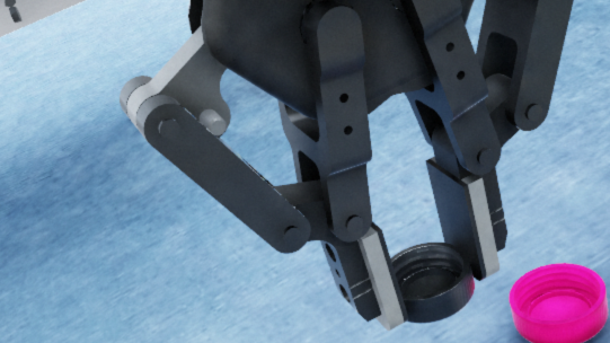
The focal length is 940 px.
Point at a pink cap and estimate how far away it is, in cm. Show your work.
Position in the image: (560, 314)
Edges: (512, 314), (606, 295)
Span in the image = √((606 - 512)² + (314 - 295)²) = 96 px
True span ≈ 3.2 cm
Distance = focal length · true span / span in the image = 940 · 3.2 / 96 = 31.3 cm
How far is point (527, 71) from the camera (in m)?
0.265
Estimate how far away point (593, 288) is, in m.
0.334
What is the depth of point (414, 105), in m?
0.280
